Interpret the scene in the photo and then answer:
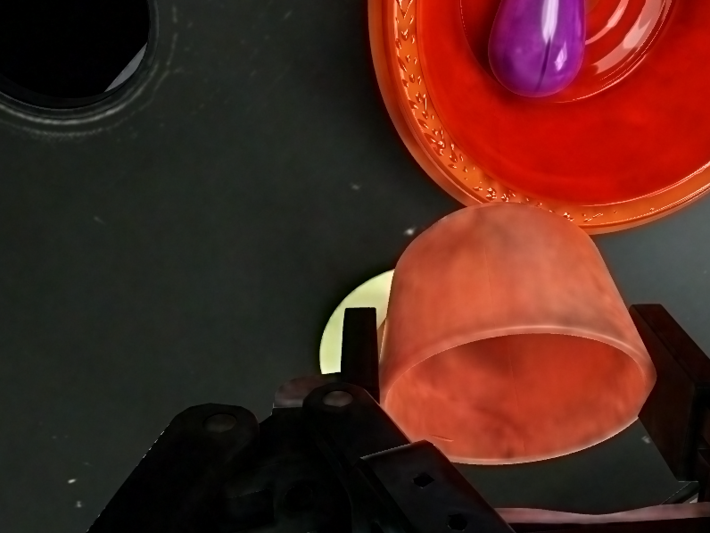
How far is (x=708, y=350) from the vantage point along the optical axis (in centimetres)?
40.6

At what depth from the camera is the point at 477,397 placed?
0.601 ft

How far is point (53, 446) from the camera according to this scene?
0.38m

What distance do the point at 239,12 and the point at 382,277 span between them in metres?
0.13

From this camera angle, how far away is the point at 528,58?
277 millimetres

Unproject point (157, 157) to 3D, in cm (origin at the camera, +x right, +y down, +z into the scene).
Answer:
(-8.2, -4.5, 31.4)

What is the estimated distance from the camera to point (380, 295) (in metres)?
0.35

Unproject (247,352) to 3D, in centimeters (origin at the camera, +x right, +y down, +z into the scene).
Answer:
(-5.2, 4.2, 36.5)

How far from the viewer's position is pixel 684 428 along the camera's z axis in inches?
5.21

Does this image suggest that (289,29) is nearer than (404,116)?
No

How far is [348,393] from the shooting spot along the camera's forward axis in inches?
4.80

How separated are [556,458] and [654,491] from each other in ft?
0.26

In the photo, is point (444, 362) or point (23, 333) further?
point (23, 333)

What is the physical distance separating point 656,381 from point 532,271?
0.114 ft

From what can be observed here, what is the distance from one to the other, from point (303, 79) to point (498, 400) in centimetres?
17.5

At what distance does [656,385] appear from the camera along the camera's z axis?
146mm
